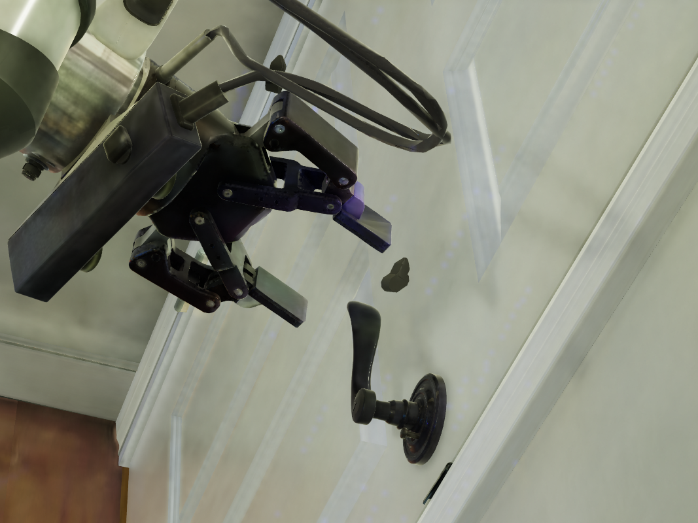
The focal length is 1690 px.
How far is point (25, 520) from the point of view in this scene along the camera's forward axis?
2173 millimetres

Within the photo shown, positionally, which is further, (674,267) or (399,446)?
(399,446)

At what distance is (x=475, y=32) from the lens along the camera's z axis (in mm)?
1318

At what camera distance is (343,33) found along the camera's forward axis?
65.4 centimetres

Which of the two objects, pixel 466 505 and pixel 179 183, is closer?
pixel 179 183

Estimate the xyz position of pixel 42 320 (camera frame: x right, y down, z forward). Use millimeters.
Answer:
(-404, 77, 2226)

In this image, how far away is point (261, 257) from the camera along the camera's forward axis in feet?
5.963

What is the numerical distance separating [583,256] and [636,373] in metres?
0.103

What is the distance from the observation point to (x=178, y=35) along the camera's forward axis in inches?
76.74

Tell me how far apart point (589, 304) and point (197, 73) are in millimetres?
1114

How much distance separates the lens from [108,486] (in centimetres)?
226.7

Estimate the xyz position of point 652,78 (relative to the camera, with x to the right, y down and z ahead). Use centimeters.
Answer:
(17.4, -10.5, 97.2)

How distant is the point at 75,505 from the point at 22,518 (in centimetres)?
7.8

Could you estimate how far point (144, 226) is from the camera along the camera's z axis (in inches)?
83.95

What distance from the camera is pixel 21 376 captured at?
7.513 feet

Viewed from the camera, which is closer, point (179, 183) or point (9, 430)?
point (179, 183)

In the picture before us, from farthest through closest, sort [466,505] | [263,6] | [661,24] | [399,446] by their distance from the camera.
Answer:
1. [263,6]
2. [399,446]
3. [466,505]
4. [661,24]

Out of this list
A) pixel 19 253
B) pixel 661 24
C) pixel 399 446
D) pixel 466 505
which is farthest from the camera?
pixel 399 446

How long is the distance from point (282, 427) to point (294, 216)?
236 millimetres

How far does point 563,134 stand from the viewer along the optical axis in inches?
42.51

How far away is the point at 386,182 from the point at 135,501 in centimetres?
90.2

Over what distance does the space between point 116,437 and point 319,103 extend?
63.39 inches

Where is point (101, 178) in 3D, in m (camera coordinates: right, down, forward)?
(-0.123, -0.041, 0.834)
